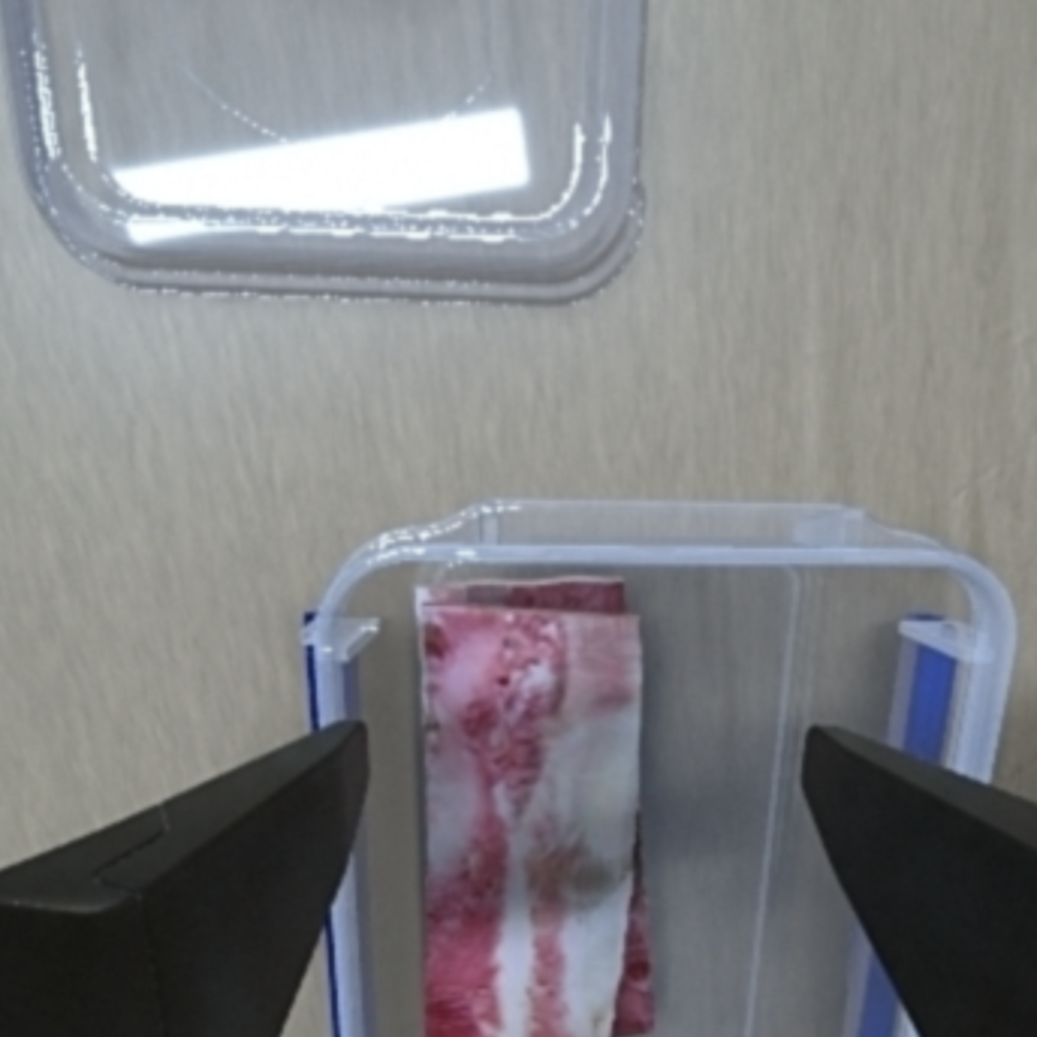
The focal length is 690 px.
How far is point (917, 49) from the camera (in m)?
0.167
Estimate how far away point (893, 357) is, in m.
0.185
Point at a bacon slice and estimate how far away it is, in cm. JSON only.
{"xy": [495, 712], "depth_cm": 17.8}
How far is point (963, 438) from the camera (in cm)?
19.1
